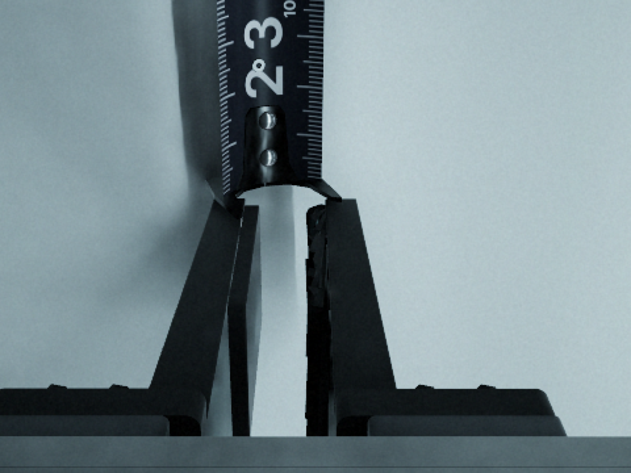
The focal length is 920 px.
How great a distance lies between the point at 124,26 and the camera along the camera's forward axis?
17.6 cm

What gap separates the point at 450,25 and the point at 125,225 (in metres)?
0.085

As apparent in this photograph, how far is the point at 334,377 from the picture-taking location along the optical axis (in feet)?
0.419

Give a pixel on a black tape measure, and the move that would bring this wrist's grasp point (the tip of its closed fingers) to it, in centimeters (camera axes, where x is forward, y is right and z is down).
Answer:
[271, 97], offset (-0.9, -0.3, -3.4)

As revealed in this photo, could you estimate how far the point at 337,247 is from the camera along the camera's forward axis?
16.8cm

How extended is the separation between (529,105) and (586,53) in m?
0.020

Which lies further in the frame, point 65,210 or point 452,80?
point 452,80

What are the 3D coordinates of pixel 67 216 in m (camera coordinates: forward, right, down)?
(0.184, -0.050, -0.004)

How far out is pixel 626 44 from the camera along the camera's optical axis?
0.757ft

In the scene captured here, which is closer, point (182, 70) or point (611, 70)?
point (182, 70)

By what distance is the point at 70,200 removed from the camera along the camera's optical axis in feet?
0.601

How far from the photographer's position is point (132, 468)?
0.319 ft

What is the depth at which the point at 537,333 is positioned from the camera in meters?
0.253

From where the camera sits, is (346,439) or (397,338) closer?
(346,439)

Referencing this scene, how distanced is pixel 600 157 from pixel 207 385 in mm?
151

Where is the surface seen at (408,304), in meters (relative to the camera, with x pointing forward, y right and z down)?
(0.230, 0.023, 0.017)

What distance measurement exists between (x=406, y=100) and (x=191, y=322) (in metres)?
0.090

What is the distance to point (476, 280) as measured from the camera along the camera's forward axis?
23.7 cm
